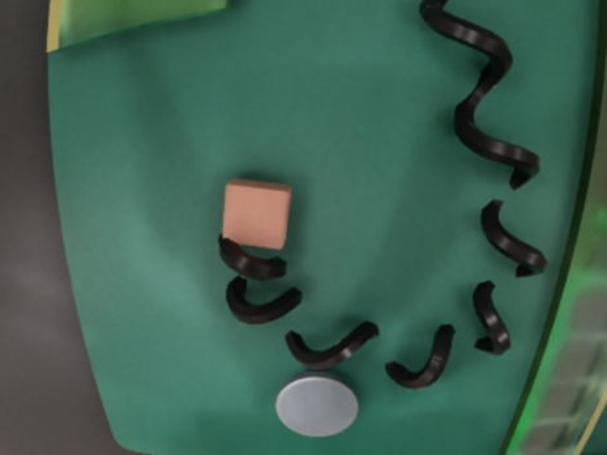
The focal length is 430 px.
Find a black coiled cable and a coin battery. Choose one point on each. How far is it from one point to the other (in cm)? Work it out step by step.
Black coiled cable: at (469, 34), depth ≈ 5.8 cm
Coin battery: at (336, 411), depth ≈ 10.1 cm
Offset in the image plane ≈ 7.3 cm
Depth offset = 10.1 − 5.8 = 4.3 cm
Straight-line distance = √(offset in the image plane² + depth offset²) = √(7.3² + 4.3²) = 8.5 cm
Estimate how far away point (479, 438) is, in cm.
11.1
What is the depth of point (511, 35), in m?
0.066
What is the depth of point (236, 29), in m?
0.066
